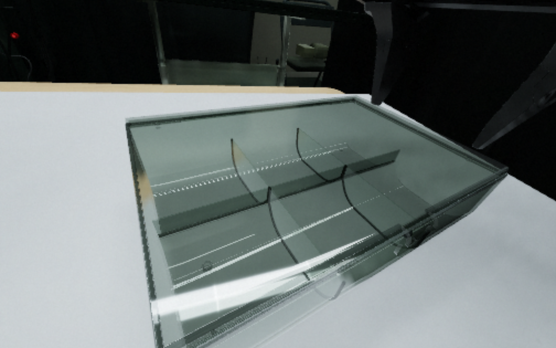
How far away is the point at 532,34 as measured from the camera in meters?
0.703

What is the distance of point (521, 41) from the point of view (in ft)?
2.386

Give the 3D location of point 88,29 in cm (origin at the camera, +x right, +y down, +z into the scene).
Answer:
(-100.6, -76.9, 120.4)

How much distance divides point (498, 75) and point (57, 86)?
1191mm

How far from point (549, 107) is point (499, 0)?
818 mm

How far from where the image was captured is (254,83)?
5.125 ft

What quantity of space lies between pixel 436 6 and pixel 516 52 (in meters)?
0.910

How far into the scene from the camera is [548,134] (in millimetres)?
665

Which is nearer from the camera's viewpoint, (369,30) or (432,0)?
(432,0)

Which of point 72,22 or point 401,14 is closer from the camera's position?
point 401,14

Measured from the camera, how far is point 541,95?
121 millimetres

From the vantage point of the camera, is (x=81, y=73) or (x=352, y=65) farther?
(x=81, y=73)

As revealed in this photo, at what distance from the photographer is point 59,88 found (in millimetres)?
308

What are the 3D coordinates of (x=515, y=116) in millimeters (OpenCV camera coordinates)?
(136, -33, 131)

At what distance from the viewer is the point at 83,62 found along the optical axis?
4.602ft

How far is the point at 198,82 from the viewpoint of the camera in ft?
4.830

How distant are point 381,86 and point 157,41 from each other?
1455 mm
